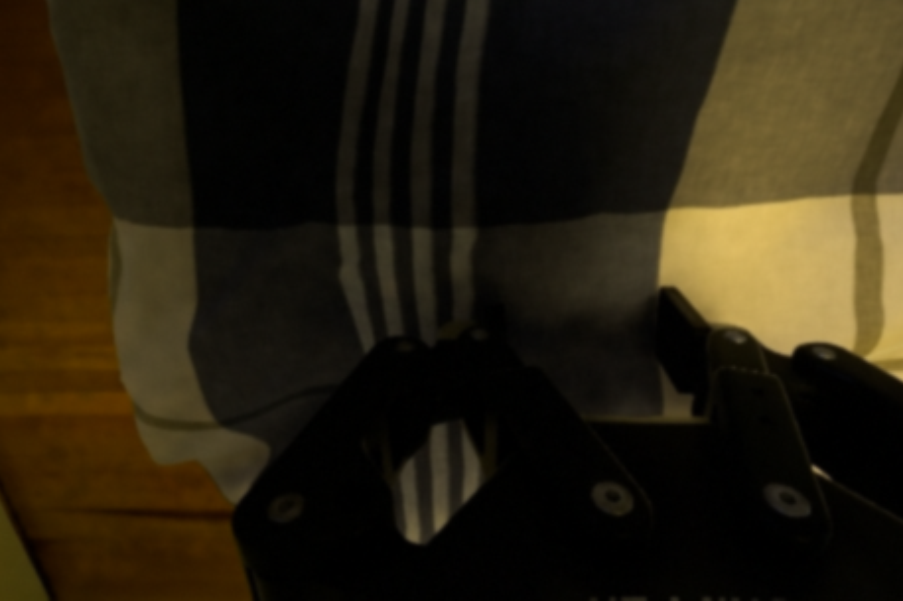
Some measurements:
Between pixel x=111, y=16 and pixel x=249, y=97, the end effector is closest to pixel x=249, y=97.
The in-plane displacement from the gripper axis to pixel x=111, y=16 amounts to 5.9 inches to the left and 3.5 inches up.
